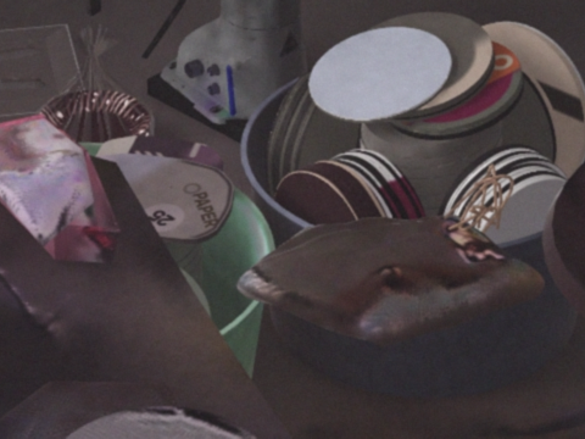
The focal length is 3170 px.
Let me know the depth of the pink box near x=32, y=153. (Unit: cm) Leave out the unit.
314
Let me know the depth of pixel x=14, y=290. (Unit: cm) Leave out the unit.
306
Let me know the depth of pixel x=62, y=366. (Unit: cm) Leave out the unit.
296
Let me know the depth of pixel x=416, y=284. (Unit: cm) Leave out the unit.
352
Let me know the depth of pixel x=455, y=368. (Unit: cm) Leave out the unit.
387
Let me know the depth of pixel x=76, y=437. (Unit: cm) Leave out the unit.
265
